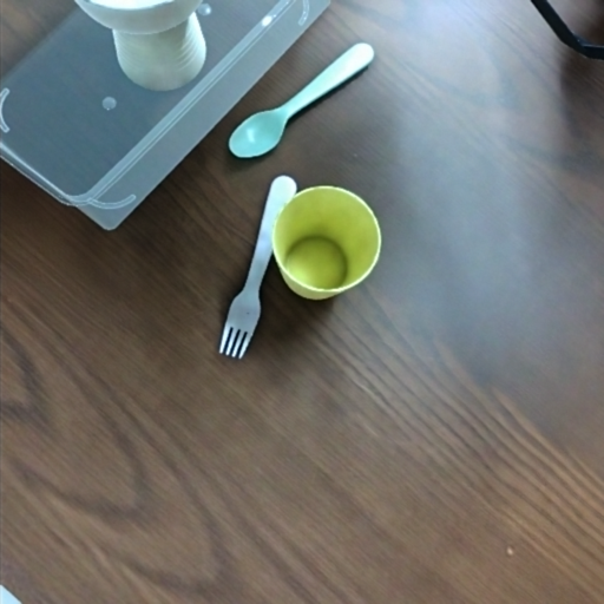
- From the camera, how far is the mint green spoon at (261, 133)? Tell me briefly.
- Somewhere near 52.4 cm.
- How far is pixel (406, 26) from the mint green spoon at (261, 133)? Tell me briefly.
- I'd say 17.1 cm.
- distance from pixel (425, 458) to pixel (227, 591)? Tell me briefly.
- approx 18.3 cm
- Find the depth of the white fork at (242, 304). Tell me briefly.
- 49.5 cm or so.
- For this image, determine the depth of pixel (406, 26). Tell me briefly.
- Pixel (406, 26) sits about 55.6 cm away.
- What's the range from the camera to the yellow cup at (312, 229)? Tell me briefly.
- Somewhere near 49.8 cm.
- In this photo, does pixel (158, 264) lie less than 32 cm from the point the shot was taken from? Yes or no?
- no
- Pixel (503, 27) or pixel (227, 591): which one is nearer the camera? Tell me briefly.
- It looks like pixel (227, 591) is nearer.
